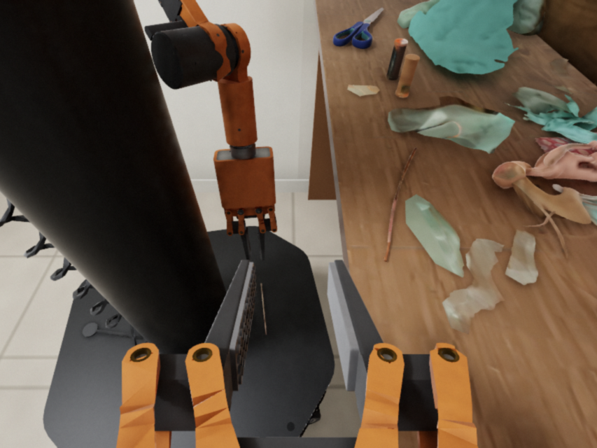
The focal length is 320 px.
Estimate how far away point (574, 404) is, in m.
0.24
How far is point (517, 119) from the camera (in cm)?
47.3
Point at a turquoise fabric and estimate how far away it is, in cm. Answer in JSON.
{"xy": [458, 50], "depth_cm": 57.2}
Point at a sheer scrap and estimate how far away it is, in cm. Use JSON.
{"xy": [458, 318], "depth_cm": 28.0}
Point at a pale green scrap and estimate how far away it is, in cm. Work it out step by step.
Position in the image: (441, 247)
Edges: (409, 198), (464, 272)
Size in pixels = √((464 − 409)² + (272 − 198)²) = 92 px
Physical size ≈ 10.1 cm
Distance = focal length × physical size ÷ size in pixels = 320 × 10.1 ÷ 92 = 35.1 cm
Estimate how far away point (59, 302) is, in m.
1.09
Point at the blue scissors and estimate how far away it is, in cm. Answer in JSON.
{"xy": [363, 31], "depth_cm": 63.7}
